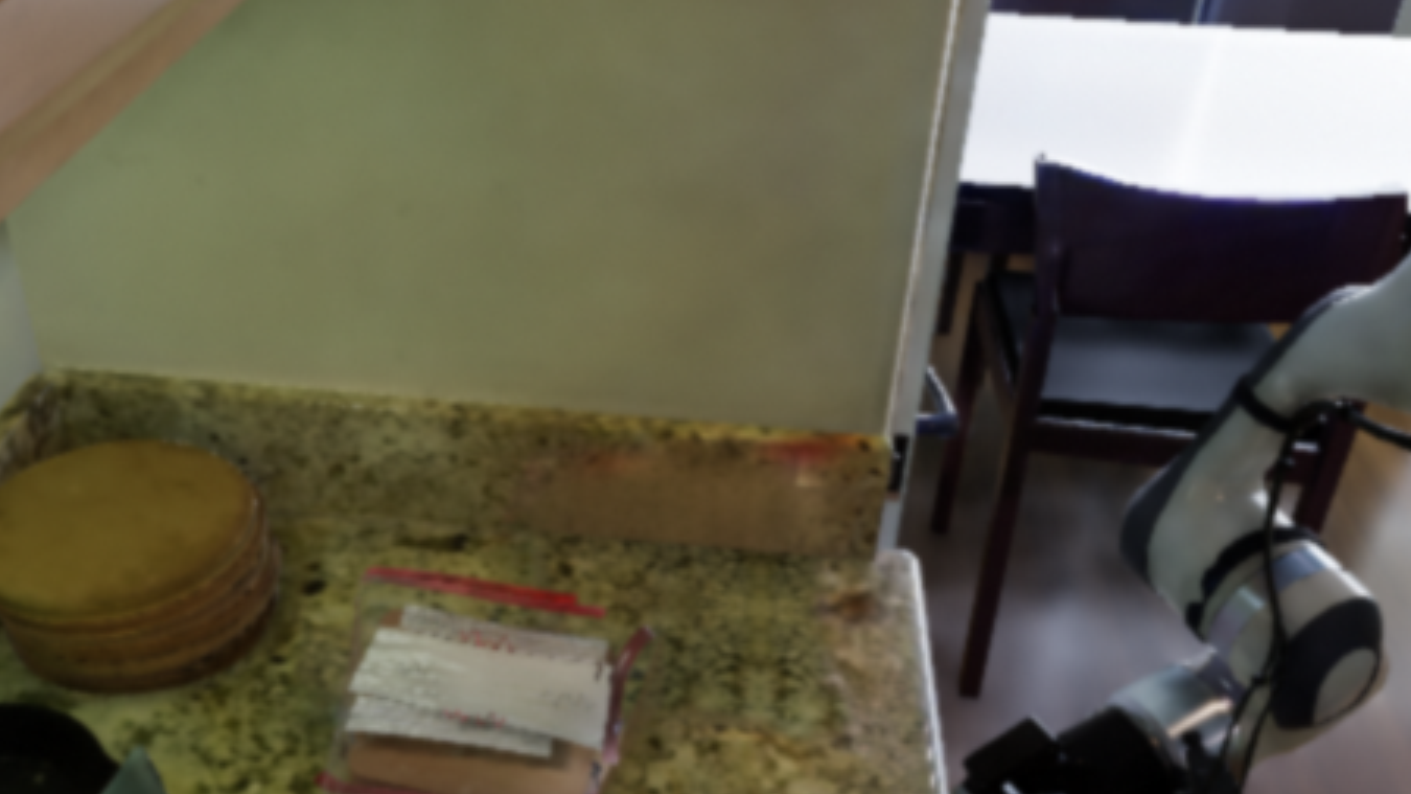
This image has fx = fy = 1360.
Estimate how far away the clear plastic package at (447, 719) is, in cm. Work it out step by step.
Real span: about 16.9 cm
Endpoints: (338, 697), (626, 757)
Apparent span = sqrt((626 - 338)^2 + (757 - 697)^2) = 294 px
Depth = focal length * real span / apparent span = 1360 * 16.9 / 294 = 78.2 cm
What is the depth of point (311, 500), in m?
1.02
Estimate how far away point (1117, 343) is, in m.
2.02
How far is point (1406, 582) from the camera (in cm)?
241.5
